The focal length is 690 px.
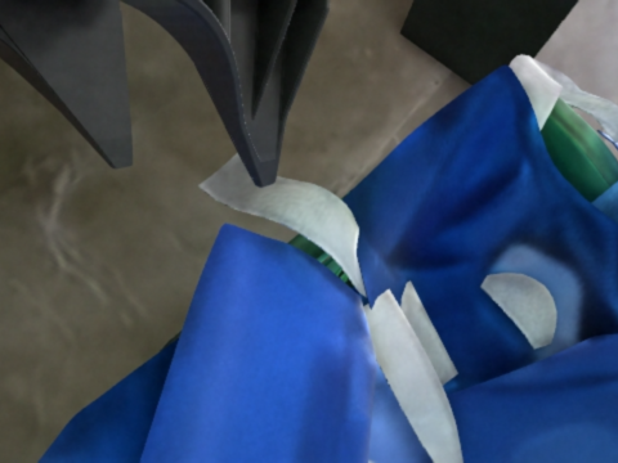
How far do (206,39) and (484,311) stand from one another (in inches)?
13.32

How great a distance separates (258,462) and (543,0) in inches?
20.49

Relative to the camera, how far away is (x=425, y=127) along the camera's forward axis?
0.401 m

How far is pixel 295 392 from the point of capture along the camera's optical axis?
0.328 m

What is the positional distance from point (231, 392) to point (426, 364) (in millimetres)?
161

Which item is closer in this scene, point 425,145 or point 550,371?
point 425,145

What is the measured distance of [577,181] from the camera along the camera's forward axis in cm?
47.2

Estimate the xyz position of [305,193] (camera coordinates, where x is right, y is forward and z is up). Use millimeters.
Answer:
(-2, 380, 21)

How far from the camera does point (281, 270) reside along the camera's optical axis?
36.1cm

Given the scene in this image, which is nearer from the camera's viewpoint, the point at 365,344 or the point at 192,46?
the point at 192,46

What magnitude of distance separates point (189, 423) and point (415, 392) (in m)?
0.173

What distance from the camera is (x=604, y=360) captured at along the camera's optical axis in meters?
0.448

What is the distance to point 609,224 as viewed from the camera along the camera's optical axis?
0.456m

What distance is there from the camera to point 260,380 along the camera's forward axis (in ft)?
1.041

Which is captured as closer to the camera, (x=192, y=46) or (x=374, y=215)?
(x=192, y=46)

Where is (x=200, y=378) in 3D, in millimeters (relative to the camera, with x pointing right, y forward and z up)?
(-49, 306, -66)

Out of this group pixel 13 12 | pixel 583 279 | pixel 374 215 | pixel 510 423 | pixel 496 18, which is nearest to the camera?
pixel 13 12

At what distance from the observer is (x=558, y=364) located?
1.489 feet

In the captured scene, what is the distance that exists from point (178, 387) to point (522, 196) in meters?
0.276

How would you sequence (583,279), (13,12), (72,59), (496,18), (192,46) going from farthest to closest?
(496,18) > (583,279) > (72,59) > (13,12) > (192,46)

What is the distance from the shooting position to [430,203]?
0.432m

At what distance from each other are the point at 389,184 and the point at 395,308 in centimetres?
8.1

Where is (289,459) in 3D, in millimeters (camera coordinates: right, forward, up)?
(-9, 312, -104)
